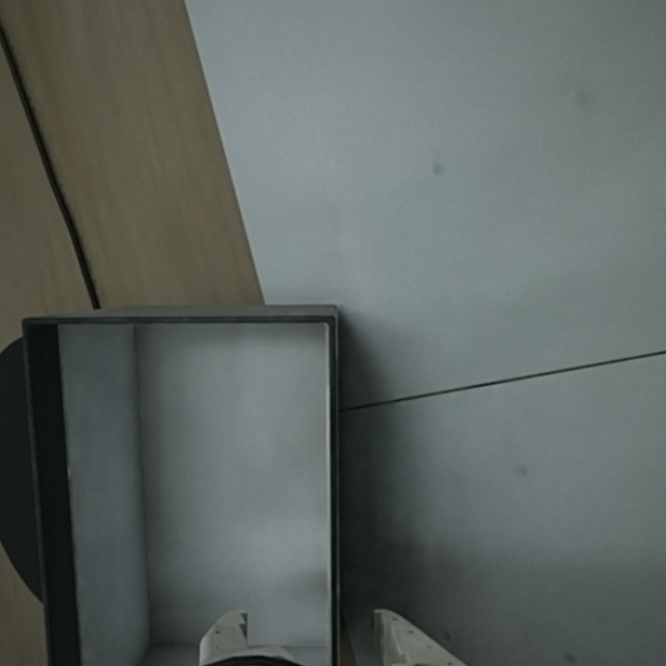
What is the depth value of point (374, 562)?
18.6 centimetres
What is the depth value of the black cord located at (79, 249)?
25.4 centimetres
What is the depth value of point (501, 5)?
14.4 centimetres
What is the depth value of point (217, 457)?
18.7 centimetres
What is the depth value of point (577, 164)?
13.9 centimetres
What is the depth value of point (292, 251)?
19.0 centimetres
Between point (160, 663) and point (657, 157), what's closest to the camera?
Point (657, 157)
I'd like to know the distance between point (577, 164) and the black cord located at (79, 249).
24.3 centimetres
